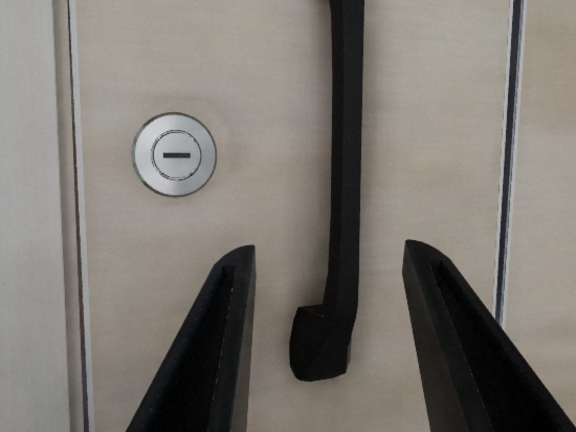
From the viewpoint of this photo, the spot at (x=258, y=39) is 149 millimetres away.
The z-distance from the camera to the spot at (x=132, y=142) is 140 millimetres.
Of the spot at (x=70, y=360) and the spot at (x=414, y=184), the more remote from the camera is the spot at (x=414, y=184).
